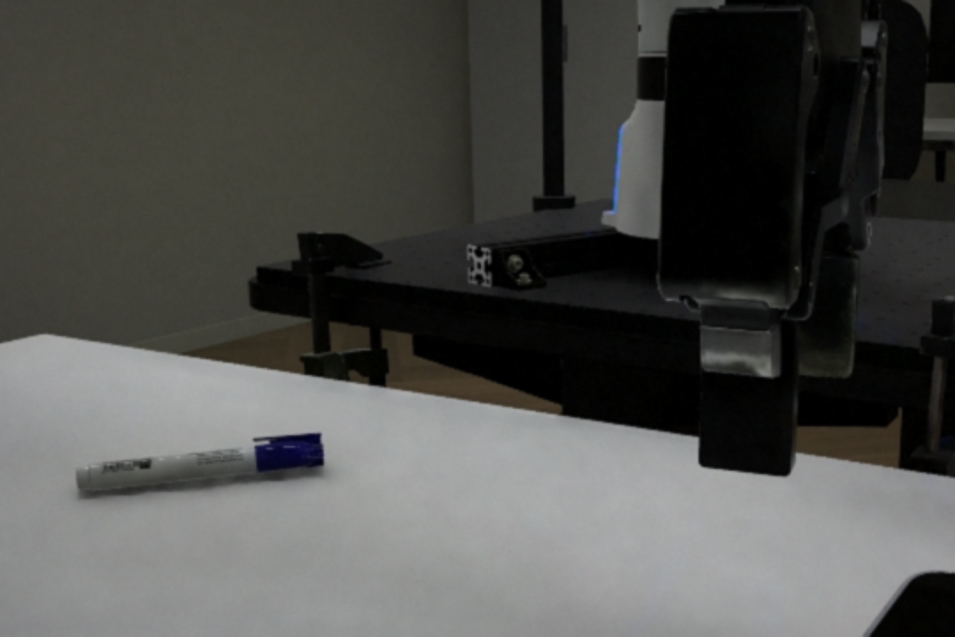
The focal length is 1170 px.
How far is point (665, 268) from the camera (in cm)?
23.4
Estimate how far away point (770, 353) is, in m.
0.24
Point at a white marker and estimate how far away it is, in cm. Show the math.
Location: (121, 471)
Edge pixels: (76, 478), (256, 459)
Size in pixels = √((256 − 76)² + (478 − 459)²) = 181 px
True size ≈ 9.4 cm
Depth = focal length × true size ÷ size in pixels = 1170 × 9.4 ÷ 181 = 60.8 cm
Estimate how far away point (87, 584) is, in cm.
51.9
